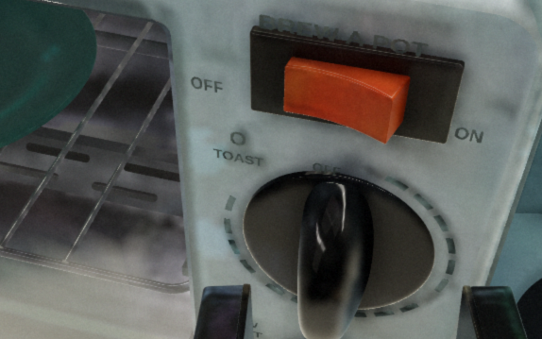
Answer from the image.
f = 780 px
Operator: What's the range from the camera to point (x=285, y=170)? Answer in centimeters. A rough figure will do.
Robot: 14 centimeters
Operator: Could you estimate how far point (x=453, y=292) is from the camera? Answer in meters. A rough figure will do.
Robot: 0.15 meters
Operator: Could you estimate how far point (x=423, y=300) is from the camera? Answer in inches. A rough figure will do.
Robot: 6 inches
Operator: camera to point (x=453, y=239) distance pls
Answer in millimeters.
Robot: 136 millimeters
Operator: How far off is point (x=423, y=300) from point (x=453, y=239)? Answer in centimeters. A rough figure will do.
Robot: 2 centimeters
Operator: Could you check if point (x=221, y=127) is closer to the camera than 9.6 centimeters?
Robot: no
